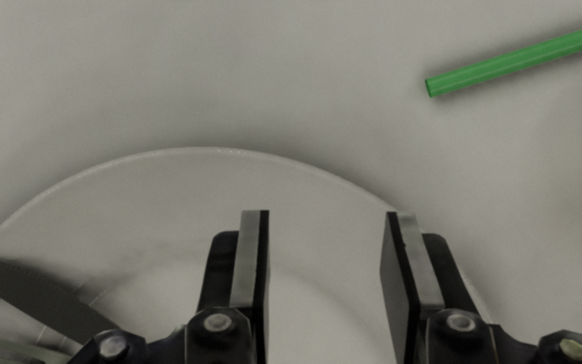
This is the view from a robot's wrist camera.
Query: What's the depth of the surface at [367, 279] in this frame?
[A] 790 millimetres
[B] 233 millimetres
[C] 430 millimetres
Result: B
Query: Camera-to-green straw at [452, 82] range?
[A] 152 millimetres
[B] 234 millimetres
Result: B
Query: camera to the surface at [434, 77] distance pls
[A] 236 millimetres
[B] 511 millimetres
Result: A
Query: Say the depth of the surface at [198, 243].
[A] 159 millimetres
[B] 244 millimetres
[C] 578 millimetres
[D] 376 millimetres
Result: B
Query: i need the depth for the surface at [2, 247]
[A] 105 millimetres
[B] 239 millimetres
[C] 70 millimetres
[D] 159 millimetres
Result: B
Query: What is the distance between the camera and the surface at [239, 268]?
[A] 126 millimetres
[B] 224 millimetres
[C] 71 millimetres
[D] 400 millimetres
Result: A
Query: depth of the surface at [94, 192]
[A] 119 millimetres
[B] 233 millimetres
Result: B
